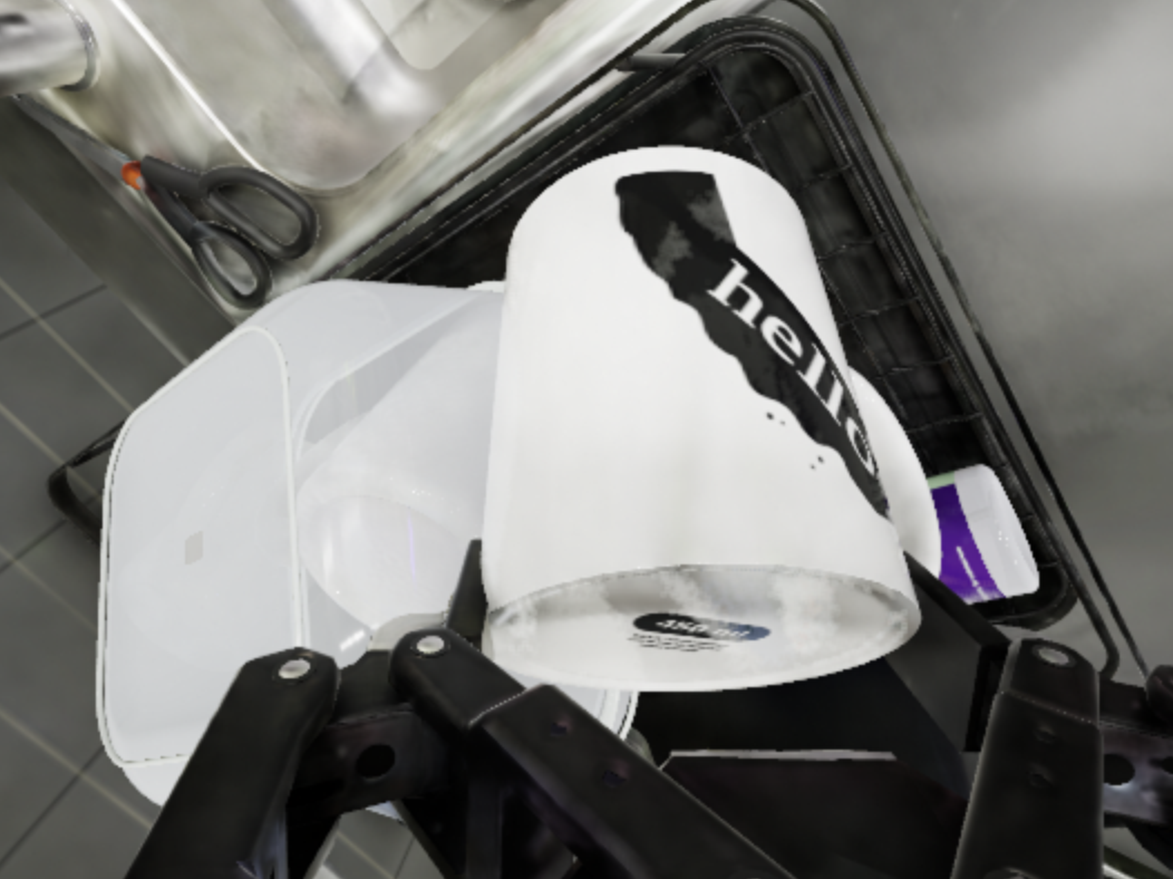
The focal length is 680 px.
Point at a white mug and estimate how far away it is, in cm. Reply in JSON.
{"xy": [723, 558], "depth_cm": 10.1}
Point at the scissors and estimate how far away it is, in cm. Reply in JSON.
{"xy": [195, 235], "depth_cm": 36.4}
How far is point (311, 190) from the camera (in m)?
0.34
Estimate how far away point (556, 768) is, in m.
0.07
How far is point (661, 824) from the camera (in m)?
0.07
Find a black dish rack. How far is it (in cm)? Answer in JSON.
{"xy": [801, 59], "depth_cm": 18.0}
